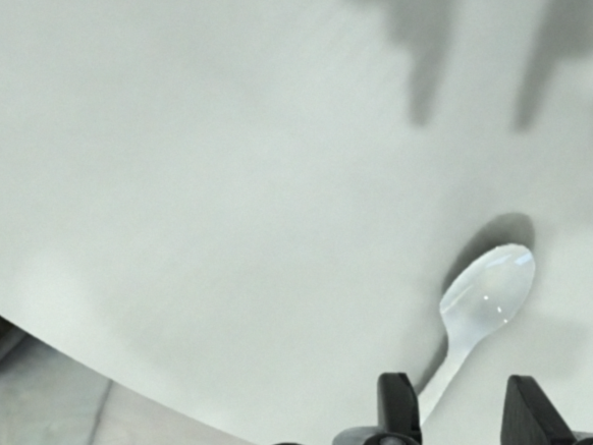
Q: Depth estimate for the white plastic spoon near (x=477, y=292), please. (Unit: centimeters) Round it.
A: 26
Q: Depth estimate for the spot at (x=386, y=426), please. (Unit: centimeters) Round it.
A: 13
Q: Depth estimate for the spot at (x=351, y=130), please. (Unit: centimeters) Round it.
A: 23
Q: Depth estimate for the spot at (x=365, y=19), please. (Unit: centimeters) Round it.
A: 21
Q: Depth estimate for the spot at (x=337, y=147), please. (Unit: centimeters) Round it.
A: 23
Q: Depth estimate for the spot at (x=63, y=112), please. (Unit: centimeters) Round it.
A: 24
